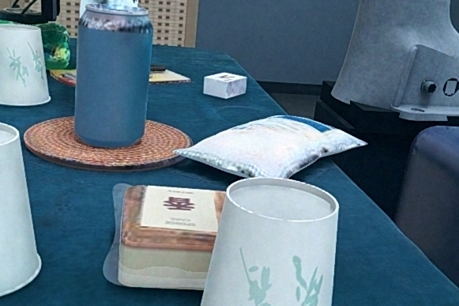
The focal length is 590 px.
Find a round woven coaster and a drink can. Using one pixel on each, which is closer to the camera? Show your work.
Round woven coaster: pixel (47, 134), depth: about 56.1 cm
Drink can: pixel (118, 32), depth: about 49.7 cm
Depths: 49.7 < 56.1
Closer: drink can
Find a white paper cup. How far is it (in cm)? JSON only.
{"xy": [17, 60], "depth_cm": 65.1}
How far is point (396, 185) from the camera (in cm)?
78.1
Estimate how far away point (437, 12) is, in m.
0.716
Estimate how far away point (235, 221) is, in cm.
26.1
